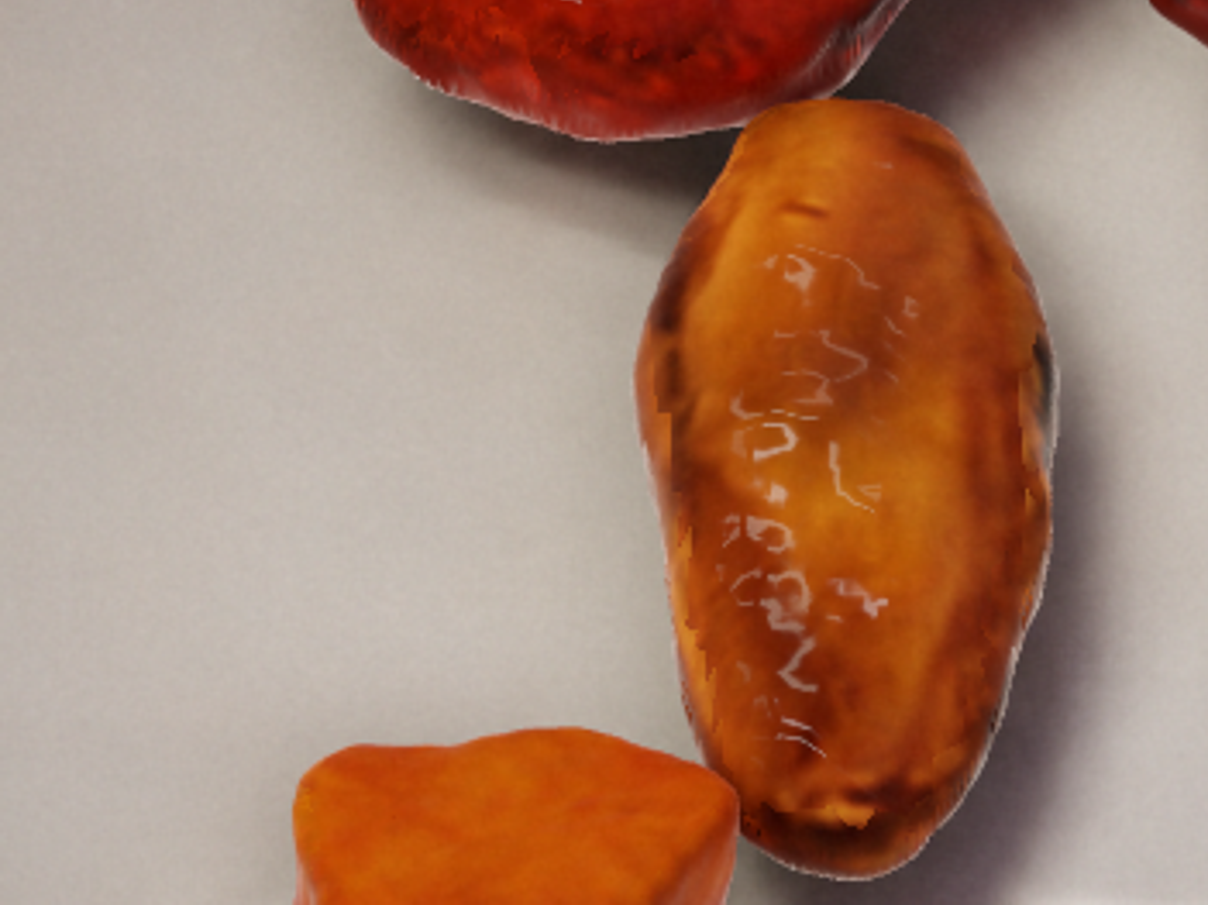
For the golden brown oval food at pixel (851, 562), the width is 3.2 cm.
